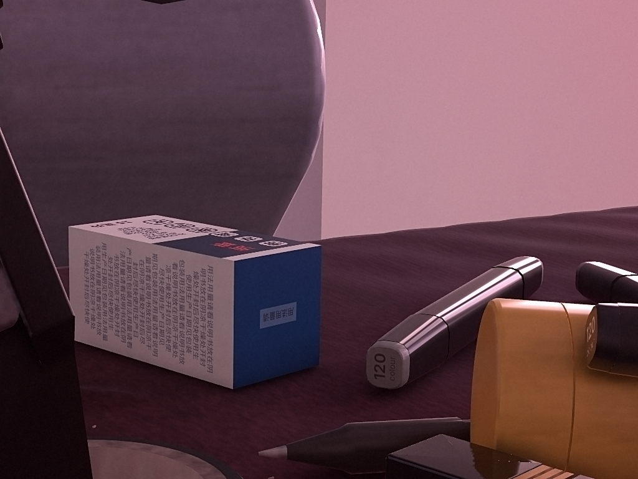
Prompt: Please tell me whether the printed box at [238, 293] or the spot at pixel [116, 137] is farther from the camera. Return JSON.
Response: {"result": "spot at pixel [116, 137]"}

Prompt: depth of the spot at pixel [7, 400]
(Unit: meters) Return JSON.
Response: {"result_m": 0.138}

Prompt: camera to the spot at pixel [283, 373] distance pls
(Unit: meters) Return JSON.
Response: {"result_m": 0.335}

